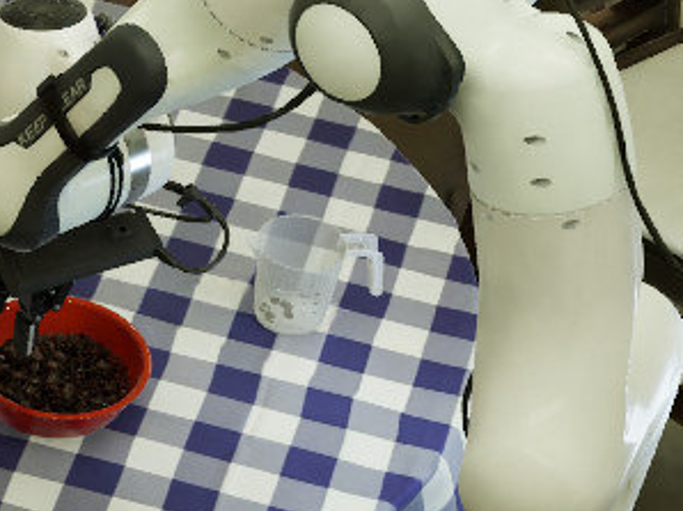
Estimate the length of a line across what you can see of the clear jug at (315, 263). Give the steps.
Real size: about 9.7 cm
Edges: (309, 215), (323, 319)
Size in the image = sqrt((323 - 309)^2 + (319 - 215)^2) = 105 px
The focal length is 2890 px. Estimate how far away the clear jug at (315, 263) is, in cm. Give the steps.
Depth = focal length * real size / size in the image = 2890 * 9.7 / 105 = 267.0 cm
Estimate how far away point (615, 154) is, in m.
1.869
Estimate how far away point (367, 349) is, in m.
2.653
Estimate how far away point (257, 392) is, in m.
2.592
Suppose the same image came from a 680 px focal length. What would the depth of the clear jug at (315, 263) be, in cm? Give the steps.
Depth = focal length * real size / size in the image = 680 * 9.7 / 105 = 62.8 cm
